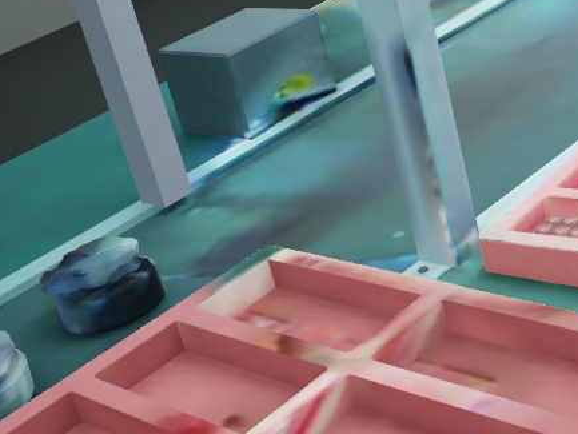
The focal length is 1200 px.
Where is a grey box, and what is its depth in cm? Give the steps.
Pixel: (243, 100)
Opposite edges: (172, 98), (326, 49)
Size in the image = √((326 − 172)² + (98 − 49)²) = 162 px
Actual size ≈ 18.5 cm
Depth = focal length × actual size ÷ size in the image = 1200 × 18.5 ÷ 162 = 137.0 cm
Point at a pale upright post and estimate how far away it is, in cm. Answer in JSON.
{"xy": [389, 0], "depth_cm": 85.6}
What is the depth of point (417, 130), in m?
0.898
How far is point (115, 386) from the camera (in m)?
0.671
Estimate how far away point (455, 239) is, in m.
0.935
